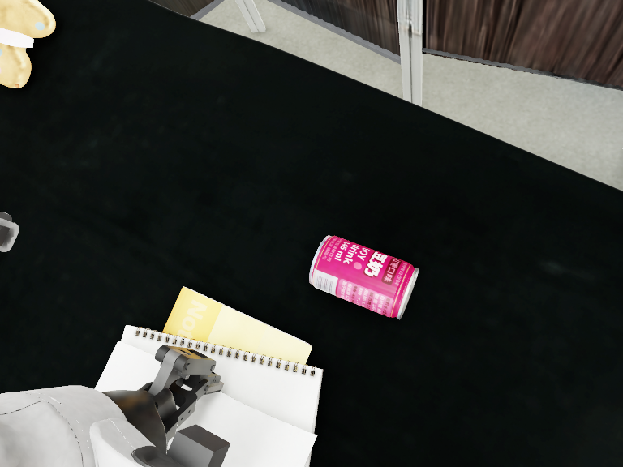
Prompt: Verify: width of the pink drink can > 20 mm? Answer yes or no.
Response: yes

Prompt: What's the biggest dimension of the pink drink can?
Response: 89 mm

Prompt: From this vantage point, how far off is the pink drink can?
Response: 427 mm

